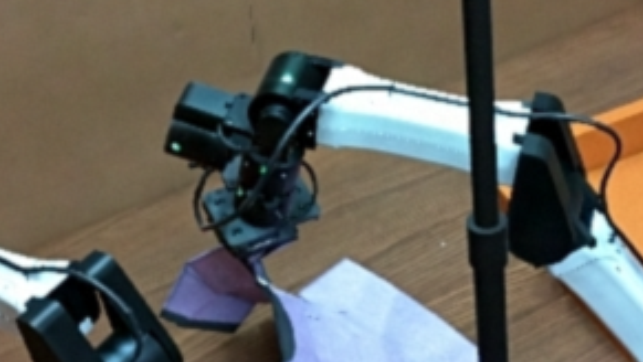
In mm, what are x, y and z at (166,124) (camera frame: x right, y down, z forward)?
(-198, -72, 1948)

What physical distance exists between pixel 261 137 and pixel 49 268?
257mm

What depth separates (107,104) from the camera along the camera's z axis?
1892 mm

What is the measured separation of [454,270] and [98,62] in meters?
0.500

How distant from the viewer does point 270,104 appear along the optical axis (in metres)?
1.342

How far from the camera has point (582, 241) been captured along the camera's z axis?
134.8 cm

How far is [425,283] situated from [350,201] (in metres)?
0.186

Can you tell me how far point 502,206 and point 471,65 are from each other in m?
0.846

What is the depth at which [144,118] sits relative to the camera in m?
1.927

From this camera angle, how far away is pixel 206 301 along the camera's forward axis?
5.625 feet

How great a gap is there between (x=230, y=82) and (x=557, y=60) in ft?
1.619

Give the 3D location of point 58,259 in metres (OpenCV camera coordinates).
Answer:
(-0.332, 0.099, 1.922)

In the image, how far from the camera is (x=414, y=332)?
68.43 inches

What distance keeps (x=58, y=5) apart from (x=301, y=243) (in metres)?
0.416

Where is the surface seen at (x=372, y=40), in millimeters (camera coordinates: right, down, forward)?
(67, -186, 2035)

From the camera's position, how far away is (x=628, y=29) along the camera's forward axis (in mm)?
2204

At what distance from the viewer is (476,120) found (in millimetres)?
1082

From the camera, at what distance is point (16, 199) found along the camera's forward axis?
1896mm
